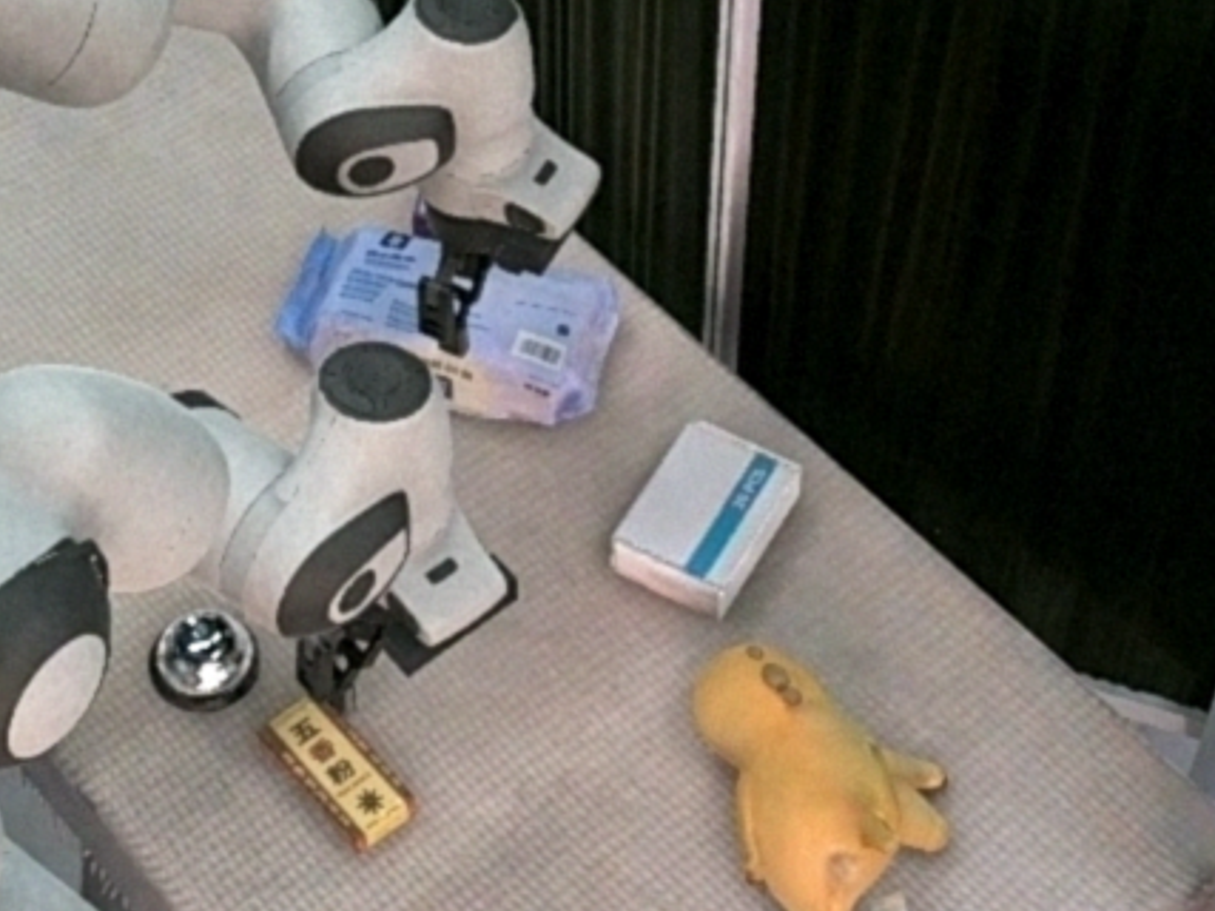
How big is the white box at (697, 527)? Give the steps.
True size ≈ 13.5 cm
Opposite edges: (657, 592), (751, 443)
Size in pixels = √((751 − 657)² + (592 − 443)²) = 176 px
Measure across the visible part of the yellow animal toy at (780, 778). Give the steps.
True size ≈ 17.1 cm
Opposite edges: (694, 716), (890, 858)
Size in pixels = √((890 − 694)² + (858 − 716)²) = 242 px
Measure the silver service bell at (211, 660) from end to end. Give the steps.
True size ≈ 8.3 cm
Opposite edges: (148, 660), (261, 660)
Size in pixels = 261 − 148 = 113 px
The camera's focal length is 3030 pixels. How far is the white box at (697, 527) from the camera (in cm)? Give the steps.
Depth = focal length × true size ÷ size in pixels = 3030 × 13.5 ÷ 176 = 232.4 cm
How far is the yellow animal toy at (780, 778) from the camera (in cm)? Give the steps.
Depth = focal length × true size ÷ size in pixels = 3030 × 17.1 ÷ 242 = 214.1 cm
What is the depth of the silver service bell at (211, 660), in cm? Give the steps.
Depth = focal length × true size ÷ size in pixels = 3030 × 8.3 ÷ 113 = 222.6 cm
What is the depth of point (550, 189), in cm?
210.2
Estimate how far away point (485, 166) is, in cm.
208.2
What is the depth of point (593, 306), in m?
2.360
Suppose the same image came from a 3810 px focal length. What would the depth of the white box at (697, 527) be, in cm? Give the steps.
Depth = focal length × true size ÷ size in pixels = 3810 × 13.5 ÷ 176 = 292.2 cm
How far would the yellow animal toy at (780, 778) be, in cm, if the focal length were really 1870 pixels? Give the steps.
Depth = focal length × true size ÷ size in pixels = 1870 × 17.1 ÷ 242 = 132.1 cm
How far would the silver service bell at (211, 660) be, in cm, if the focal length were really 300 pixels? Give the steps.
Depth = focal length × true size ÷ size in pixels = 300 × 8.3 ÷ 113 = 22.0 cm
